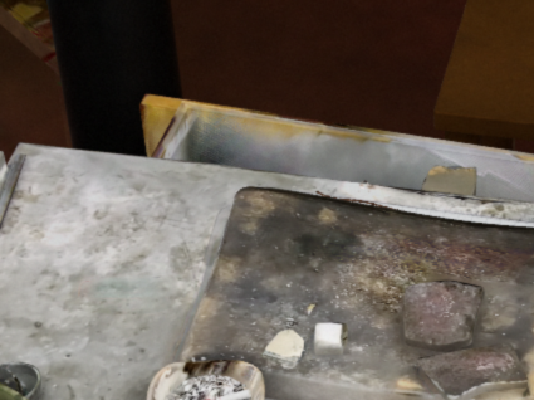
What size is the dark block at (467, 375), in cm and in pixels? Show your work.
Real span ≈ 7.4 cm
Edges: (431, 383), (521, 365)
Span in the image = √((521 − 431)² + (383 − 365)²) = 92 px
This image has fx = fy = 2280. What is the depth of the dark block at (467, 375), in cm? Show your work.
Depth = focal length × real span ÷ span in the image = 2280 × 7.4 ÷ 92 = 183.4 cm
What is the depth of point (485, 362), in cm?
182.2
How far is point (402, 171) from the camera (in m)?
2.341
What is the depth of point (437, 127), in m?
2.800
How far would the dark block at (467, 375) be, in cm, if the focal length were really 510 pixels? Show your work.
Depth = focal length × real span ÷ span in the image = 510 × 7.4 ÷ 92 = 41.0 cm
